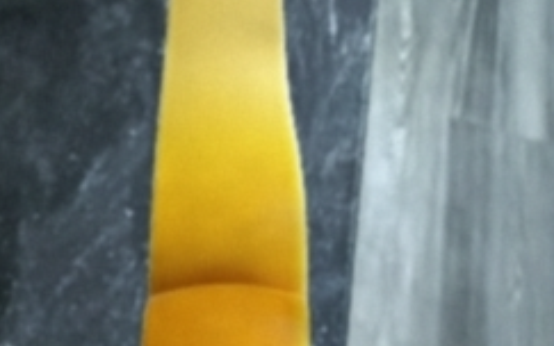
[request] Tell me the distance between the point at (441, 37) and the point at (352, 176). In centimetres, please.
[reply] 127.1 centimetres
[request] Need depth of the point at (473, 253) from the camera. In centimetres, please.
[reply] 154.5 centimetres
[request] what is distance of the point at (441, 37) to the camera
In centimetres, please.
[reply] 173.0 centimetres
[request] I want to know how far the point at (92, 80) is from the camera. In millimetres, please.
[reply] 484 millimetres
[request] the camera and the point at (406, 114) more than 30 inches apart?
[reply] Yep
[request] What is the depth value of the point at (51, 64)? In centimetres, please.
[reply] 48.3 centimetres
